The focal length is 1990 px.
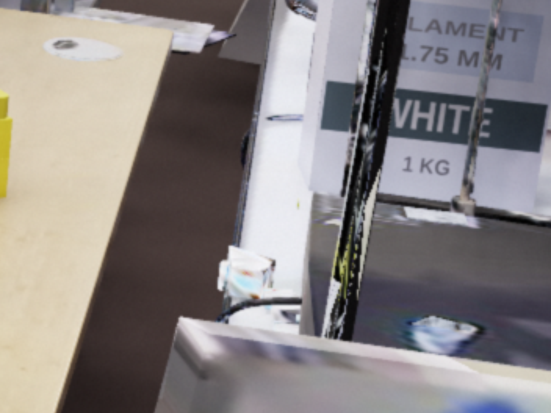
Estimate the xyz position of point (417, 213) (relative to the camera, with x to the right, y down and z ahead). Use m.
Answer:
(0.111, 0.006, 1.559)

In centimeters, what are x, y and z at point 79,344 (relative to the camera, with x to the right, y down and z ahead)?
(-15.3, 10.8, 155.5)

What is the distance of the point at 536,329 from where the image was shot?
4.581 ft

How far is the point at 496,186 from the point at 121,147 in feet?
1.310

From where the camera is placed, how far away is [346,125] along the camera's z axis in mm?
1793

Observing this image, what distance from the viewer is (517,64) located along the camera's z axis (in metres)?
1.778

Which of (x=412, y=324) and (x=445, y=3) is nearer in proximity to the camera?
(x=412, y=324)

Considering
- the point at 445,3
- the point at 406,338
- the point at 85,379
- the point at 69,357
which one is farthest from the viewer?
the point at 85,379

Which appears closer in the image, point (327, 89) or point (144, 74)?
point (327, 89)

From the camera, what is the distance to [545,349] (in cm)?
138.3

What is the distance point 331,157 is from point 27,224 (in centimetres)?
27.9

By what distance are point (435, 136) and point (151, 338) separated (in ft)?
5.770

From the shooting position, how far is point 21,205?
180.2 cm

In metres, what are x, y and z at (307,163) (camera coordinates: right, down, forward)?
(0.029, -0.039, 1.826)

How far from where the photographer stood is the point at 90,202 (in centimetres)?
183.2

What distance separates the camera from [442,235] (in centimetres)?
152.2

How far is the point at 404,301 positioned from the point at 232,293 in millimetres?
187

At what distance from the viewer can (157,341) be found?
137.19 inches

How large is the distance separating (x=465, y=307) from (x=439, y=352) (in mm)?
49

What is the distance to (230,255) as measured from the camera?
5.126 feet

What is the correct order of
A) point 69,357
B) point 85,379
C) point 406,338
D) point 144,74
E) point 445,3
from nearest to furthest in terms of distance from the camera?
point 406,338 < point 69,357 < point 445,3 < point 144,74 < point 85,379

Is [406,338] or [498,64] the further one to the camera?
[498,64]

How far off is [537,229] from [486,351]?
0.211 metres
